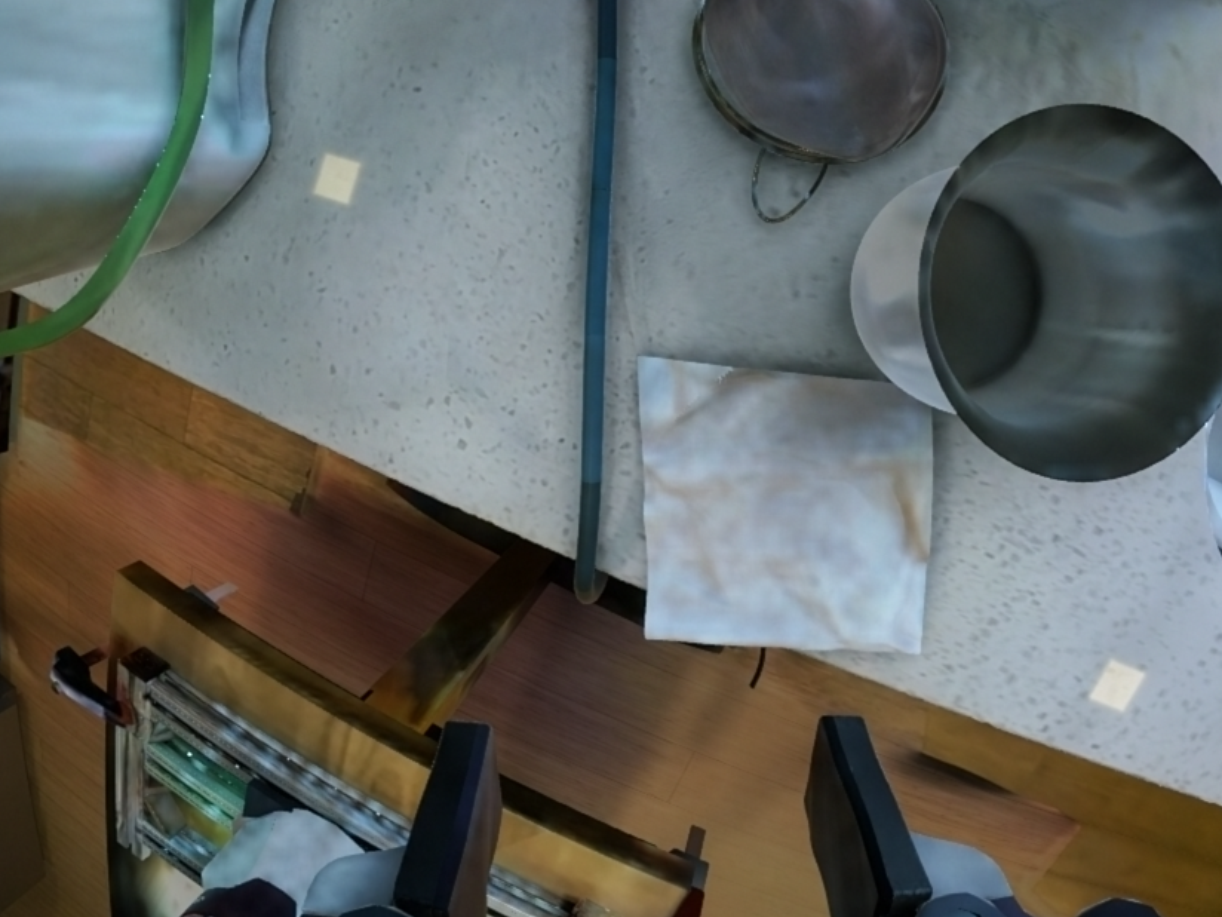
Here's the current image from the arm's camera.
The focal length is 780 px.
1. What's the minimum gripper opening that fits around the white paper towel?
4.7 inches
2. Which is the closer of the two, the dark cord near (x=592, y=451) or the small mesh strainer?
The small mesh strainer
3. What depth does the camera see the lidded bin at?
7.4 inches
